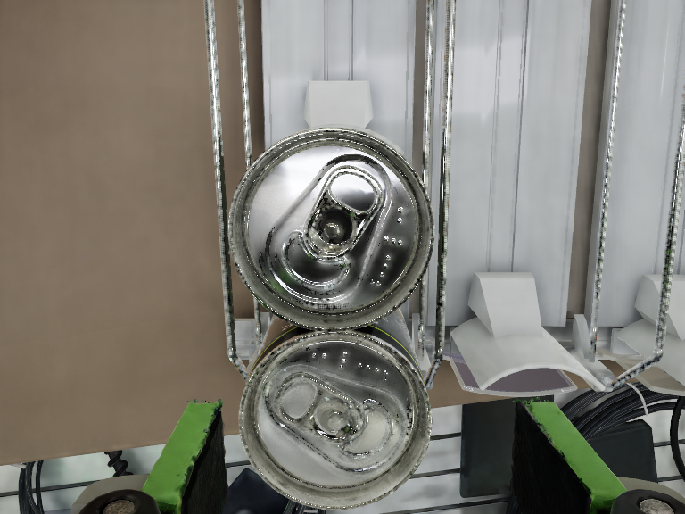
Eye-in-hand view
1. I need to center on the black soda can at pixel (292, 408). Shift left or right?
Relative to the gripper, the black soda can at pixel (292, 408) is on the left.
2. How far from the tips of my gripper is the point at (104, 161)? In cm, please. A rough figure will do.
Distance from the claw tips to the point at (104, 161) is estimated at 19 cm.
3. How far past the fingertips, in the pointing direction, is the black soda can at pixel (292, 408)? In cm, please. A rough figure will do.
Measured along the approach axis, the fingertips are short of the black soda can at pixel (292, 408) by 2 cm.
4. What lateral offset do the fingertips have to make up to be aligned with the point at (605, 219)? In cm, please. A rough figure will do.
In the left-right direction, the point at (605, 219) is displaced from the claw by 10 cm right.
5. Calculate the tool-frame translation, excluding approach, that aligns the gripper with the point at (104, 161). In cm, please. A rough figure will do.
The alignment correction needed for the point at (104, 161) in the gripper's frame is 11 cm left and 6 cm up.
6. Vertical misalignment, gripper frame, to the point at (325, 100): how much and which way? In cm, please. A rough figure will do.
In the end effector frame, the vertical misalignment between the approach axis and the point at (325, 100) is 8 cm up.
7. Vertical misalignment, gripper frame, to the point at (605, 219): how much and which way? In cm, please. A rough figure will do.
In the wrist view, the vertical jog that puts the tool tip in line with the point at (605, 219) is 4 cm up.
